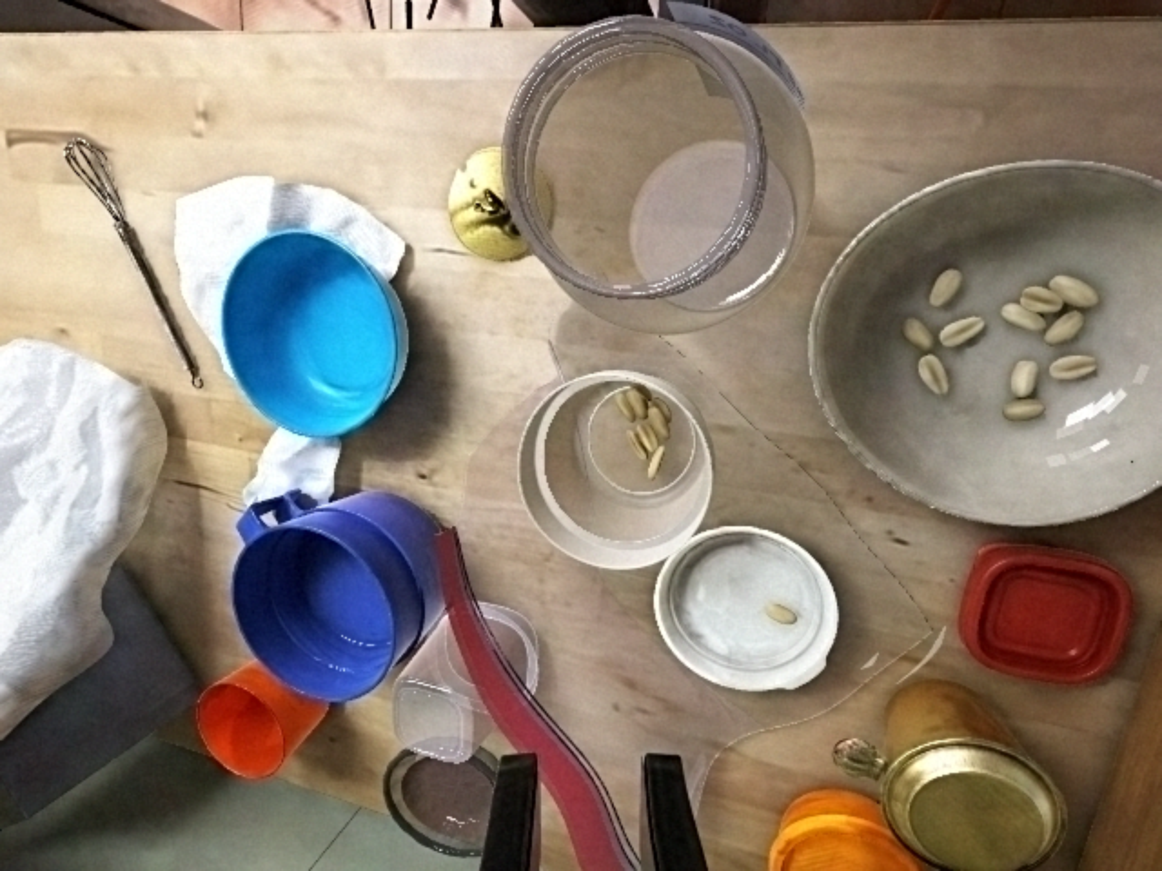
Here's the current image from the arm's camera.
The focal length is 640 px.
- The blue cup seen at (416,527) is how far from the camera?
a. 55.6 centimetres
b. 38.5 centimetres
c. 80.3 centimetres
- b
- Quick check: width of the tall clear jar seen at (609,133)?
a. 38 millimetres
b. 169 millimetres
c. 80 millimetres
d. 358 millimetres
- c
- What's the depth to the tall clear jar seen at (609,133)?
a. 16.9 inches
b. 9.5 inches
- b
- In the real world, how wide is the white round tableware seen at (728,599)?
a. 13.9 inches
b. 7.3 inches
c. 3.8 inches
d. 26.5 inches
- c
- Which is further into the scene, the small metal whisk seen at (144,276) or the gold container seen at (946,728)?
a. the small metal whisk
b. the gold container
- a
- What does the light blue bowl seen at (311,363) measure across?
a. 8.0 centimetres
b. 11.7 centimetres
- b
